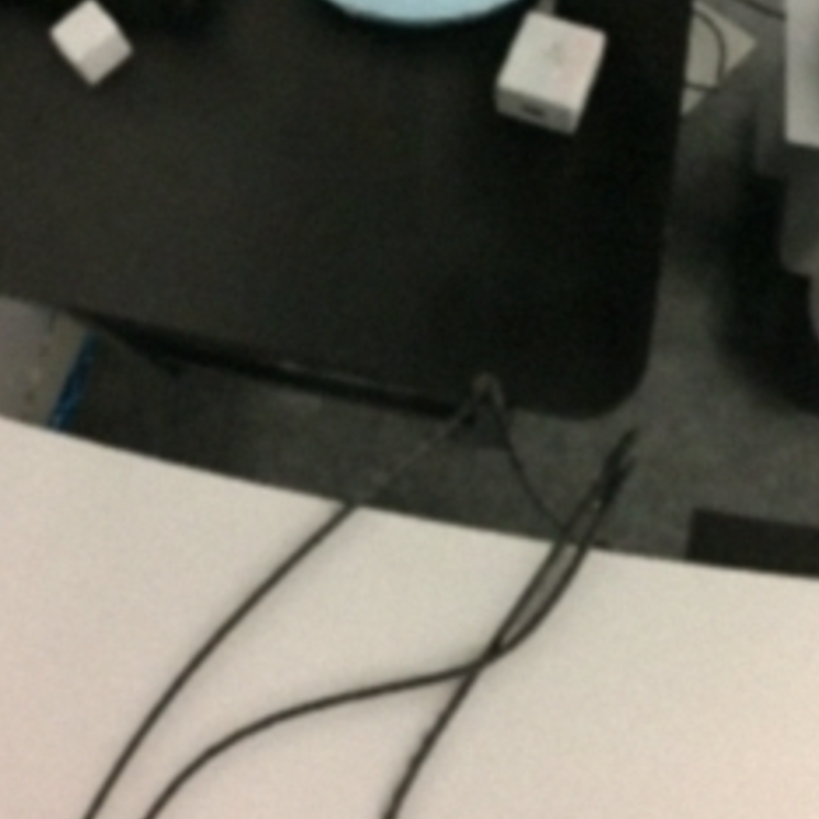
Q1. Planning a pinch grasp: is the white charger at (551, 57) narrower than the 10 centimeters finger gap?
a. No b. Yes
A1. b

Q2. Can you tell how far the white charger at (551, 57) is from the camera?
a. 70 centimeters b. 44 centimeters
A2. b

